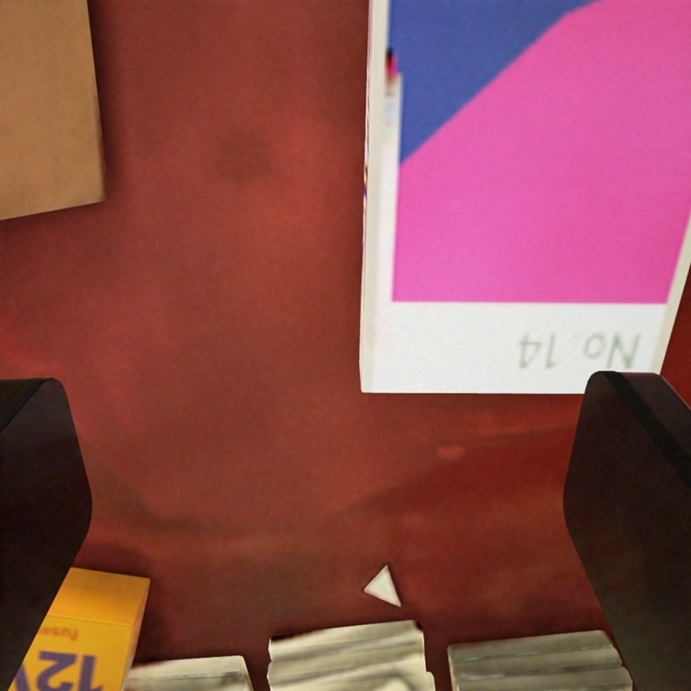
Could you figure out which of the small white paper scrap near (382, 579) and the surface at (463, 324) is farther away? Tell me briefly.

The small white paper scrap near (382, 579), it's more distant.

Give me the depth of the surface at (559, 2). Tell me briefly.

It's roughly 15.2 centimetres from the lens.

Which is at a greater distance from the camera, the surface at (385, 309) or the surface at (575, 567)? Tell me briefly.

The farther one is the surface at (575, 567).

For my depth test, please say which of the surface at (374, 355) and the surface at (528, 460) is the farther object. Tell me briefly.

The surface at (528, 460) is farther.

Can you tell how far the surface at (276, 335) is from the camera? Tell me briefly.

It's about 23.8 centimetres away.

